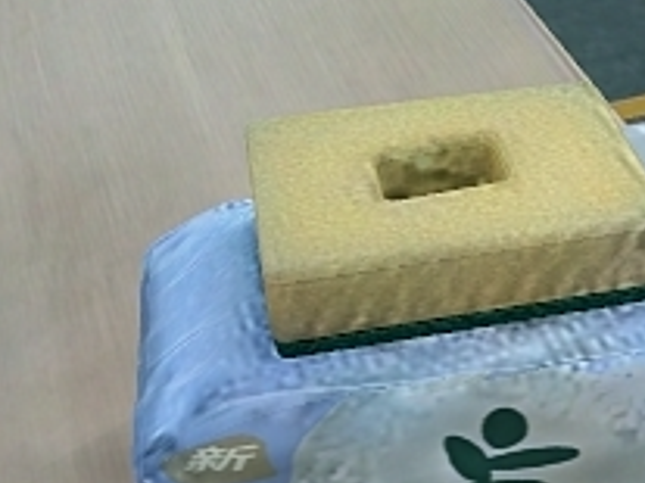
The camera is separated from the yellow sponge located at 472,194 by 0.39 meters.
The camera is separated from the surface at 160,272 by 0.45 meters.
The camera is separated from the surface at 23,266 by 0.61 meters.
